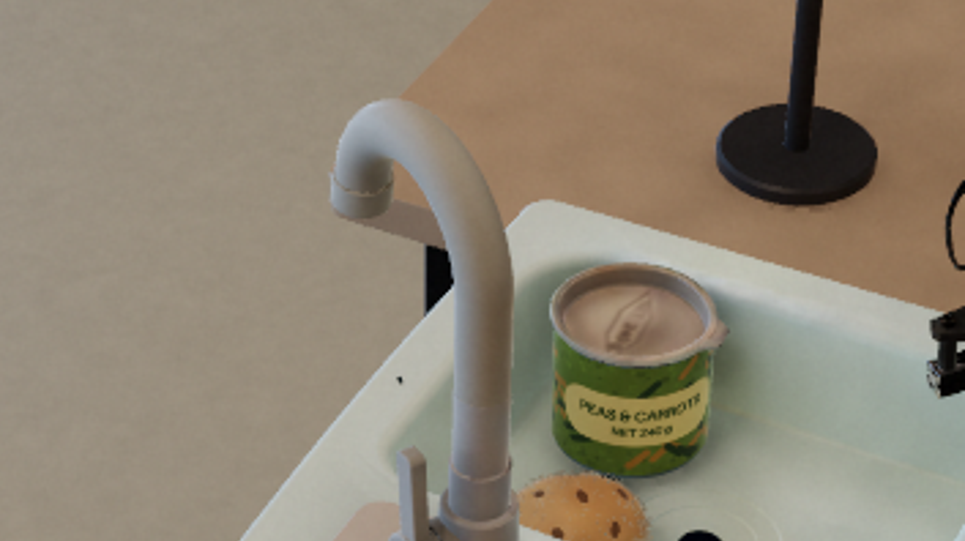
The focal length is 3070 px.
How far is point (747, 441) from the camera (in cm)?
123.6
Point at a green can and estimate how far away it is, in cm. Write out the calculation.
Pixel: (646, 416)
Opposite edges: (552, 400), (708, 419)
Size in the image = sqrt((708 - 552)**2 + (419 - 400)**2) = 157 px
Actual size ~ 6.2 cm
Distance from the camera = focal length * actual size / size in the image = 3070 * 6.2 / 157 = 121.2 cm
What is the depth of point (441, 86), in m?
1.53
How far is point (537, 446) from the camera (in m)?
1.24
